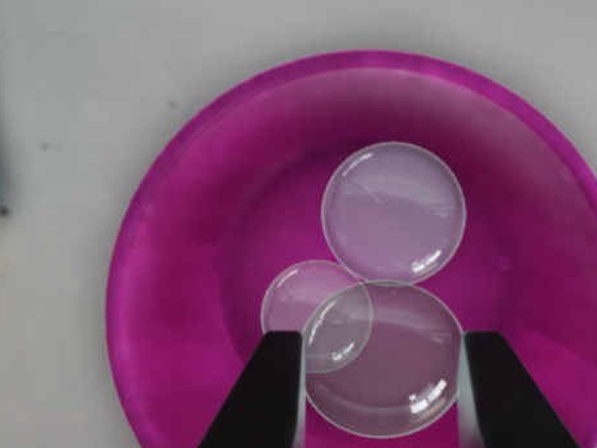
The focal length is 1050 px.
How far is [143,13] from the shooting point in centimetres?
15.2

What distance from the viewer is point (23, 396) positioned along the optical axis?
0.512ft

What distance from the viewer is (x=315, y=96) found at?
0.130m

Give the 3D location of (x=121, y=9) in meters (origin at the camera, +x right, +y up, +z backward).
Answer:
(-0.026, 0.031, -0.152)

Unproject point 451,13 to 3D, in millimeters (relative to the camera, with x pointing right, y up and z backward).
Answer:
(22, 30, -149)

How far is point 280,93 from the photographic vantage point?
122 millimetres

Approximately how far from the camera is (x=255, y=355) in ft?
0.353

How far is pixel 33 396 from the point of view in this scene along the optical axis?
6.14 inches

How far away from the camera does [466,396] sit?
0.107 meters

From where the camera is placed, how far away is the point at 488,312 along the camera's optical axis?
0.479ft
